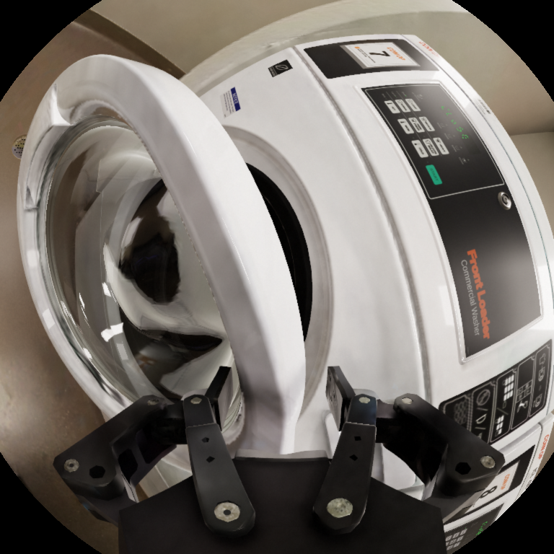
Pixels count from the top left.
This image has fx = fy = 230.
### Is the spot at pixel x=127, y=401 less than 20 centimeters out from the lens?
No

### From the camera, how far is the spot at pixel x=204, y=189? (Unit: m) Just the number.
0.078

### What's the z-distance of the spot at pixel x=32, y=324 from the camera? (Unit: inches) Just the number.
15.1

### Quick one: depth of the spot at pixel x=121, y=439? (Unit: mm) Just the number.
50

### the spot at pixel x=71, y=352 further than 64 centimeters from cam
No

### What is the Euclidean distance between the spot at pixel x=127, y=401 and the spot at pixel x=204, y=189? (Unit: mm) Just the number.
384

